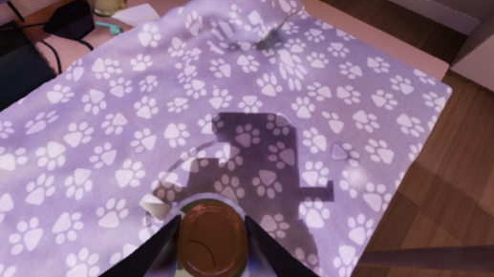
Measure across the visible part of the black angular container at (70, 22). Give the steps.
Real span ≈ 8.3 cm
Edges: (48, 33), (91, 13)
Span in the image = √((91 − 48)² + (33 − 13)²) = 47 px
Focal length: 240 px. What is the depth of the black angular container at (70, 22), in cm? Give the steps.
Depth = focal length × real span / span in the image = 240 × 8.3 / 47 = 42.4 cm
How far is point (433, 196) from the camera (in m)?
1.021
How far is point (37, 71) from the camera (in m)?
0.378
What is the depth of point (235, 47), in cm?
40.8
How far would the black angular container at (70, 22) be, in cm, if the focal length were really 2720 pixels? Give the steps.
Depth = focal length × real span / span in the image = 2720 × 8.3 / 47 = 480.3 cm
